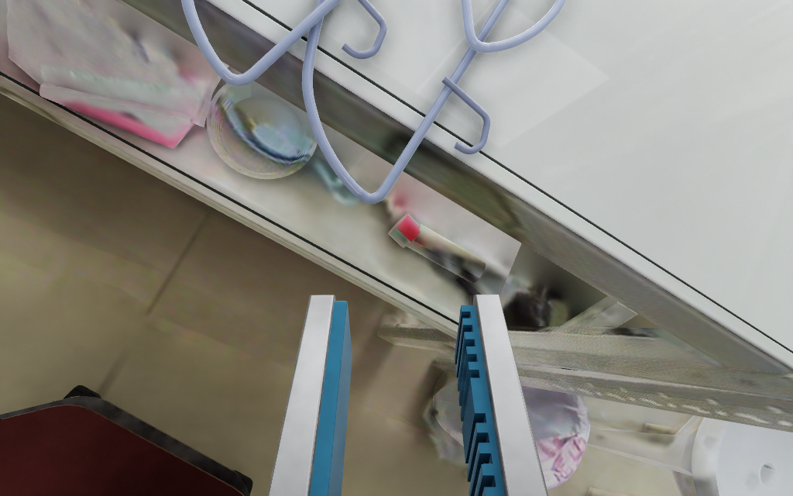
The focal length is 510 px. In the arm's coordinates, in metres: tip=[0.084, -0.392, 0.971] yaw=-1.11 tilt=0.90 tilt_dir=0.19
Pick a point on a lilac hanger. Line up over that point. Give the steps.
Lilac hanger: pixel (409, 149)
Spot straight below the gripper: (245, 320)
Offset right in the picture ≈ 0.036 m
Offset up in the picture ≈ 0.082 m
Picture right, in the arm's axes = (cos(yaw), sin(yaw)) = (cos(-1.11), sin(-1.11)) = (0.445, -0.896)
Picture up, in the arm's axes = (-sin(yaw), cos(yaw)) = (0.896, 0.445)
Move = offset right × picture right + offset up × picture up = 0.036 × (0.445, -0.896) + 0.082 × (0.896, 0.445) = (0.089, 0.004) m
Target = tip + move = (0.084, -0.392) + (0.089, 0.004) = (0.173, -0.388) m
Distance to move = √(0.089² + 0.004²) = 0.089 m
Lined up before the move (within 0.02 m)? 0.089 ≥ 0.02, so no
